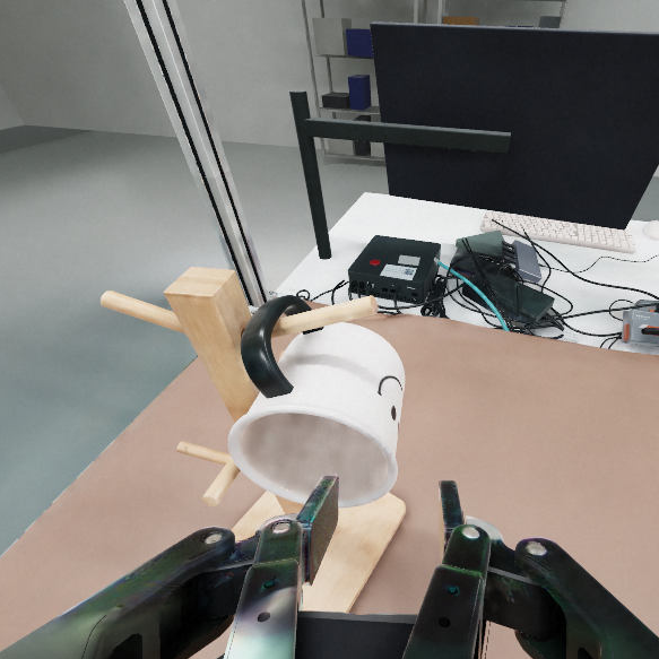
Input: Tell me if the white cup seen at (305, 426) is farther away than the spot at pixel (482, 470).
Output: No
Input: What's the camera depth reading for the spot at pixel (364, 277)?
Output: Estimated at 0.773 m.
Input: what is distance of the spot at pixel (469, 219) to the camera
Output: Estimated at 1.047 m.
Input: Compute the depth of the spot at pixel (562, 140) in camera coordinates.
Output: Its depth is about 0.570 m.
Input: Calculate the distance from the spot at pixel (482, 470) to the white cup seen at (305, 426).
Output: The distance is about 0.291 m.
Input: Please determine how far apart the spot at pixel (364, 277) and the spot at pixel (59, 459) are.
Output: Approximately 1.389 m.
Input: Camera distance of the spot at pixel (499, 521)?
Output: Roughly 0.369 m from the viewpoint.
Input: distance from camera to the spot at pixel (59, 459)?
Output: It's roughly 1.537 m from the lens.
